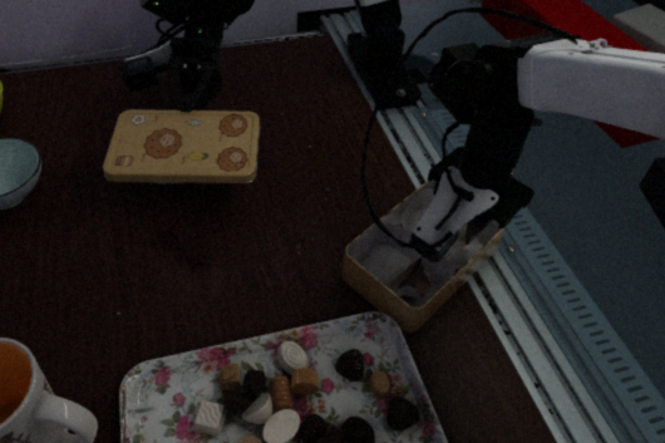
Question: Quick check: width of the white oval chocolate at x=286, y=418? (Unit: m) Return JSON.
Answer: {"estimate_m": 0.039}

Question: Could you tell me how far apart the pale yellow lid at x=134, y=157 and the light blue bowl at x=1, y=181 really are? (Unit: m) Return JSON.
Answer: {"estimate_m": 0.201}

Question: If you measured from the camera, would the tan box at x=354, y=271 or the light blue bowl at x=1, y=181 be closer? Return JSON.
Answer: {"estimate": "tan box"}

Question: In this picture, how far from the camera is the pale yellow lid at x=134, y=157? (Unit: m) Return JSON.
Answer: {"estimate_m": 0.757}

